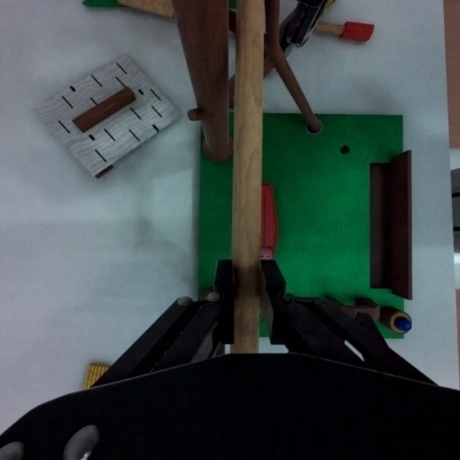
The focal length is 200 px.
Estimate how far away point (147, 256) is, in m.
0.236
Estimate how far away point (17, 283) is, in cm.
23.5
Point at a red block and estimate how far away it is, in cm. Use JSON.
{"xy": [366, 33], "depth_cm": 23.2}
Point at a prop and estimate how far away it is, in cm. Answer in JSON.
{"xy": [286, 72], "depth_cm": 14.8}
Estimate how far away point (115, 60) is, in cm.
24.1
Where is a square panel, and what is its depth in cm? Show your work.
Pixel: (96, 138)
Edge pixels: (64, 144), (148, 79)
Size in pixels = √((148 − 64)² + (144 − 79)²) = 106 px
True size ≈ 12.1 cm
Depth = focal length × true size / size in pixels = 200 × 12.1 / 106 = 22.8 cm
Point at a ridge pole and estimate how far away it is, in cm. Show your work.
Pixel: (253, 121)
Edge pixels: (233, 176), (261, 176)
Size in pixels = 261 − 233 = 28 px
True size ≈ 1.4 cm
Depth = focal length × true size / size in pixels = 200 × 1.4 / 28 = 10.0 cm
